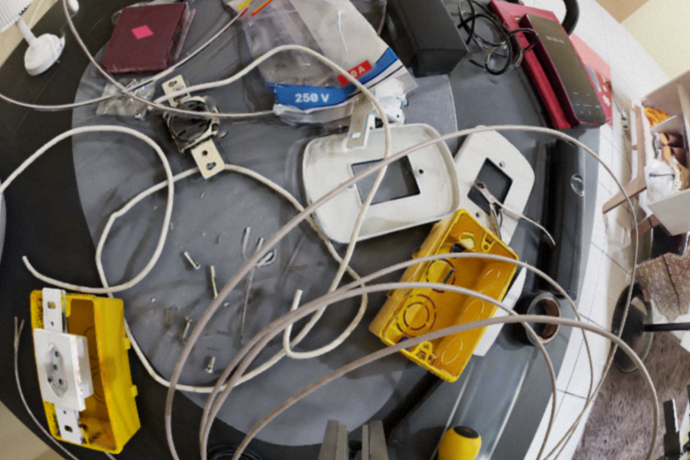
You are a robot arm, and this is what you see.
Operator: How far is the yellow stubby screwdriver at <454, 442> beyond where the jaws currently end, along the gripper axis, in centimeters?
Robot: 9.2 centimeters
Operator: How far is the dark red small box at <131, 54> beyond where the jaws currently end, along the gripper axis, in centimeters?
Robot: 13.1 centimeters
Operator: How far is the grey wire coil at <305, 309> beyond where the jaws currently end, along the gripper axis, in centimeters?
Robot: 5.0 centimeters
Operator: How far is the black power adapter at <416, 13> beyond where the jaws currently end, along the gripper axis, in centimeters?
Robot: 19.3 centimeters
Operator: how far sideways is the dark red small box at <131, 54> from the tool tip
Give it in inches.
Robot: left by 7.8 inches
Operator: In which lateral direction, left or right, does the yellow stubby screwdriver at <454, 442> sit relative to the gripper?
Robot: right
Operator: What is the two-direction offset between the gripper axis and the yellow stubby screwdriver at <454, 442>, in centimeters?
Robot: right by 7.1 centimeters and down by 10.6 centimeters
